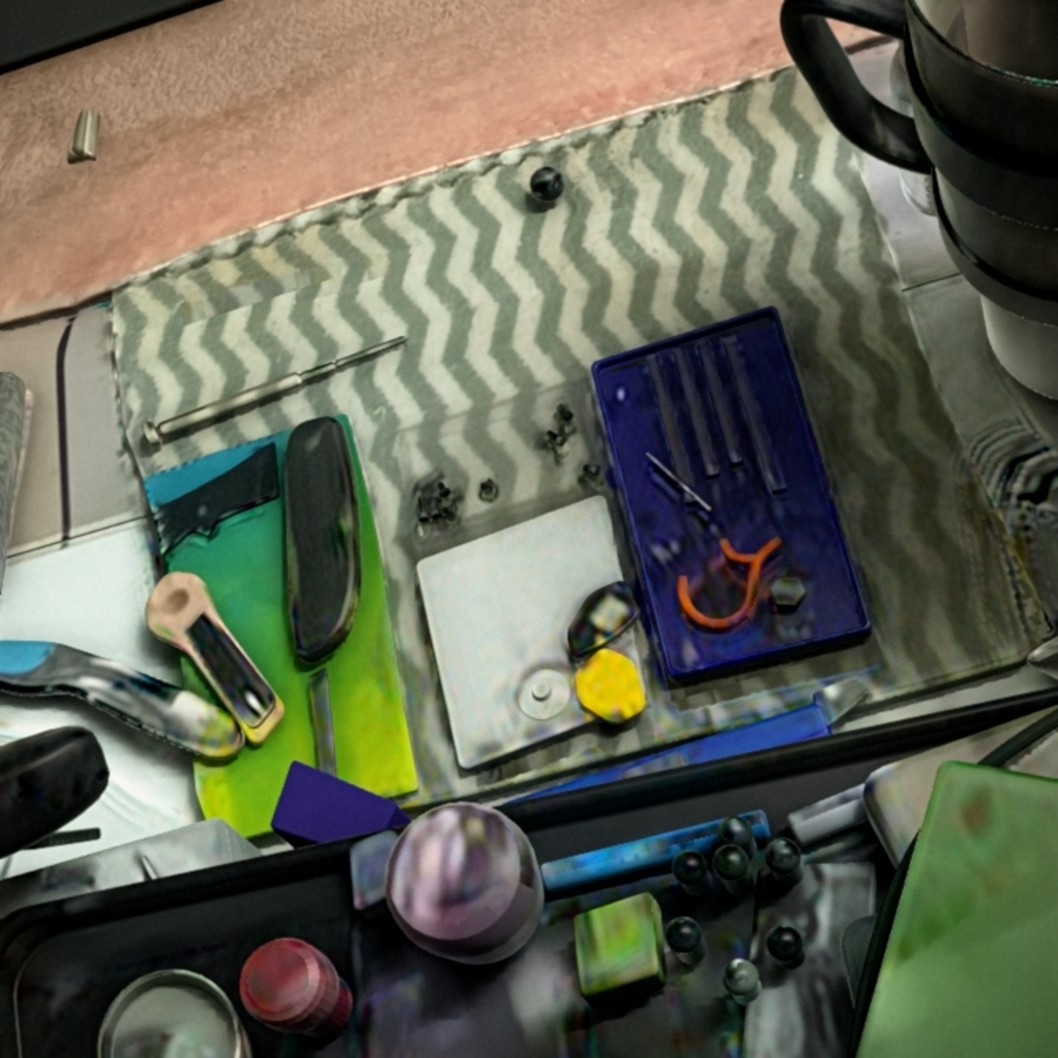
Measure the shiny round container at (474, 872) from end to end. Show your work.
Physical size ≈ 4.1 cm
Opposite edges: (443, 806), (482, 964)
Apparent size = √((482 - 443)² + (964 - 806)²) = 163 px
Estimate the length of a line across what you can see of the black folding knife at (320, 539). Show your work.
Physical size ≈ 2.6 cm
Opposite edges: (286, 541), (360, 538)
Apparent size = √((360 - 286)² + (541 - 538)²) = 74 px
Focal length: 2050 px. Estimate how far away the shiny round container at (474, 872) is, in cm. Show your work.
Depth = focal length · physical size / apparent size = 2050 · 4.1 / 163 = 51.6 cm
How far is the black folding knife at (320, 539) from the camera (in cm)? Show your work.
Depth = focal length · physical size / apparent size = 2050 · 2.6 / 74 = 72.0 cm
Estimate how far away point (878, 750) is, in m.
0.537
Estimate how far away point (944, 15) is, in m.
0.584
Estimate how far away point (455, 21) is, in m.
0.809
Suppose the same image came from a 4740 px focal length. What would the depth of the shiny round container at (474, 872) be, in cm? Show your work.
Depth = focal length · physical size / apparent size = 4740 · 4.1 / 163 = 119.2 cm
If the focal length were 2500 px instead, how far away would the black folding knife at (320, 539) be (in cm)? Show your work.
Depth = focal length · physical size / apparent size = 2500 · 2.6 / 74 = 87.8 cm
